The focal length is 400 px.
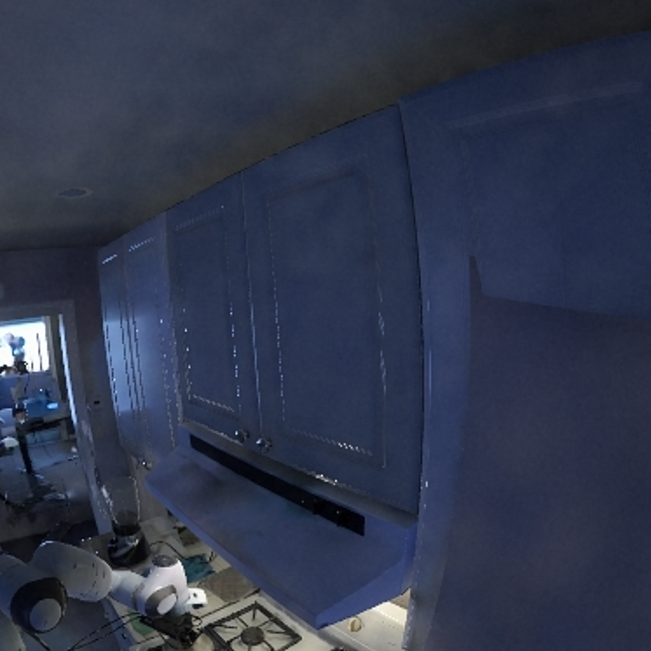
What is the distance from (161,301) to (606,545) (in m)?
1.137

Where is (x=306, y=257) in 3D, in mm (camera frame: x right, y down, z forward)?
(-31, -112, 659)

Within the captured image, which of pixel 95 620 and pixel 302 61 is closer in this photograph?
pixel 302 61

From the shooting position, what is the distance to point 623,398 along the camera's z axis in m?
0.335

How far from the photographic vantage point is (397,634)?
83.8 cm

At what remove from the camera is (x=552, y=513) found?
38.2cm

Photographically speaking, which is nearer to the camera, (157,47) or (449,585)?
(449,585)

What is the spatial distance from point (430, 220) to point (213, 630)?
4.563 ft

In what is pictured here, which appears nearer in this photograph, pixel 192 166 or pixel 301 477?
pixel 301 477

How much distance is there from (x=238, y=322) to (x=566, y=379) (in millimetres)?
625

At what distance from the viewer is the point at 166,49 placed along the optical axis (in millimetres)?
515

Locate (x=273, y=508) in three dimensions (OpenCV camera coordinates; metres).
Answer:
(-0.096, 0.364, 0.738)

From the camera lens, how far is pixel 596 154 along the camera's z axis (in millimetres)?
330

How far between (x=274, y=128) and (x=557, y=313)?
82.5 cm

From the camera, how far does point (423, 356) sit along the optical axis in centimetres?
53.8

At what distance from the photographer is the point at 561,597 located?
356mm

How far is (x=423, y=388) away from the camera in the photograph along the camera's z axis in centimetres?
54.1

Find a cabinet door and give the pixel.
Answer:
[360, 358]
